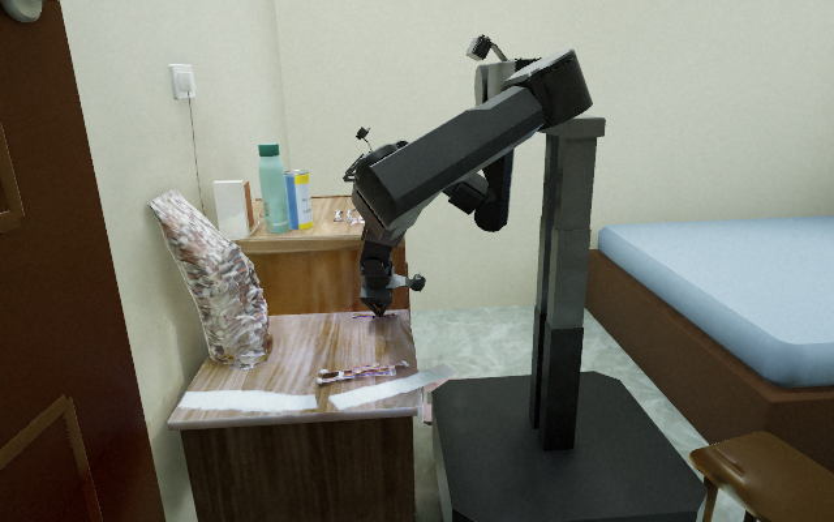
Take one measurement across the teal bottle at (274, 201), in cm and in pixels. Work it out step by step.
Actual span ~ 17.8 cm
Edges: (269, 156), (278, 233)
Apparent span = sqrt((278 - 269)**2 + (233 - 156)**2) = 78 px
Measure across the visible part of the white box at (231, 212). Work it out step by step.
Actual span ~ 12.9 cm
Edges: (227, 181), (235, 237)
Apparent span = sqrt((235 - 227)**2 + (237 - 181)**2) = 57 px
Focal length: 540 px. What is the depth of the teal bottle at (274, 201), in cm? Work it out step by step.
Depth = focal length * actual span / apparent span = 540 * 17.8 / 78 = 123.2 cm
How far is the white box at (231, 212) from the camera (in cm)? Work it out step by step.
Depth = focal length * actual span / apparent span = 540 * 12.9 / 57 = 122.2 cm
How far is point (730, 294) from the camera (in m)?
1.831
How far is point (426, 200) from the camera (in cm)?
83.9
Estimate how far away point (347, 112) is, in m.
2.487
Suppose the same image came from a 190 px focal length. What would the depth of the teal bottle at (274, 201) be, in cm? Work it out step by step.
Depth = focal length * actual span / apparent span = 190 * 17.8 / 78 = 43.4 cm
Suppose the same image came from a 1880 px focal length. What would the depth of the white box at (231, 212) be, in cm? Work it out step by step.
Depth = focal length * actual span / apparent span = 1880 * 12.9 / 57 = 425.5 cm
